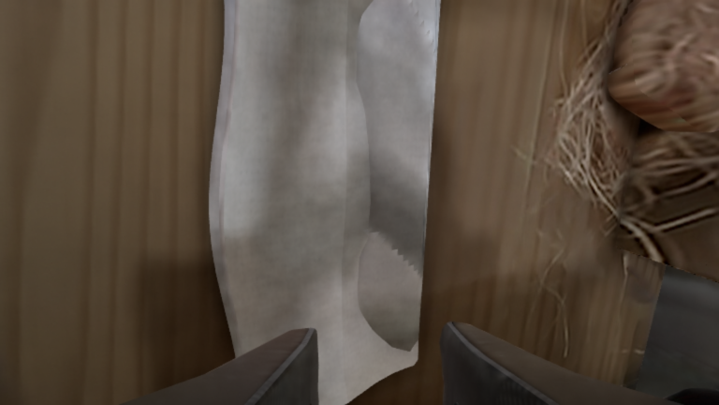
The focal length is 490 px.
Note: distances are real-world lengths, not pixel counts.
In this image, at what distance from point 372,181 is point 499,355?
3.31 inches

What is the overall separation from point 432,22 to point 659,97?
9.2 centimetres

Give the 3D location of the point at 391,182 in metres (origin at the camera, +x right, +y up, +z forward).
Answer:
(0.009, 0.006, 0.145)

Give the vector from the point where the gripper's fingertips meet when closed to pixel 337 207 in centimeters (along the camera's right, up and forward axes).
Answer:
(-1.0, 2.6, 4.6)

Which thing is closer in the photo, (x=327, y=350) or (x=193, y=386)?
(x=193, y=386)

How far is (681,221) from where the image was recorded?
0.203 m

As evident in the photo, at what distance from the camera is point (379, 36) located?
0.132 meters

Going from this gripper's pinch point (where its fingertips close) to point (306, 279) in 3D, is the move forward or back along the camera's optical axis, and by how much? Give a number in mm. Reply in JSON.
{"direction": "forward", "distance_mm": 49}

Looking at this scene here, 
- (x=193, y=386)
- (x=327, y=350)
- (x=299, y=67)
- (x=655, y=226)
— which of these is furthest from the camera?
(x=655, y=226)

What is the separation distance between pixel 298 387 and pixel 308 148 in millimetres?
76

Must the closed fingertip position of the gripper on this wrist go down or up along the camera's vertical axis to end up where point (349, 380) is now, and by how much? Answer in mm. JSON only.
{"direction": "down", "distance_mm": 26}

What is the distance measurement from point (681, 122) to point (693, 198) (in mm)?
41

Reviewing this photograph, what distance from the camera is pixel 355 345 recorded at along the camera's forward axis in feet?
0.497

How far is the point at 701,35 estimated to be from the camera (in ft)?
0.533

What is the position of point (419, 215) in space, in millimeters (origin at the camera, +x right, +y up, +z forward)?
(19, -4, 153)

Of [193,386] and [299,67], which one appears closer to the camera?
[193,386]

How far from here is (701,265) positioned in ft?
0.648

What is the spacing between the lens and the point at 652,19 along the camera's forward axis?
173mm

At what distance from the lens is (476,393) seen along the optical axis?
0.206 ft

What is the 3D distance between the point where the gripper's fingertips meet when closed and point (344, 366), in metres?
0.064

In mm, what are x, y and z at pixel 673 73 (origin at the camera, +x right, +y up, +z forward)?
(106, 43, 166)

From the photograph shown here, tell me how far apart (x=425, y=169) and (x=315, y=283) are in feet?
0.155

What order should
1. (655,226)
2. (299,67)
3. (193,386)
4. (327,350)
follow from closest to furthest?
(193,386)
(299,67)
(327,350)
(655,226)

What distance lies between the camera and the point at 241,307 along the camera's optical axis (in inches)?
5.05

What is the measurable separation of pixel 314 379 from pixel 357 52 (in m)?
0.084

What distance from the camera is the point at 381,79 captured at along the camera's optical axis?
0.135 meters

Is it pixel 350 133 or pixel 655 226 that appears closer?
pixel 350 133
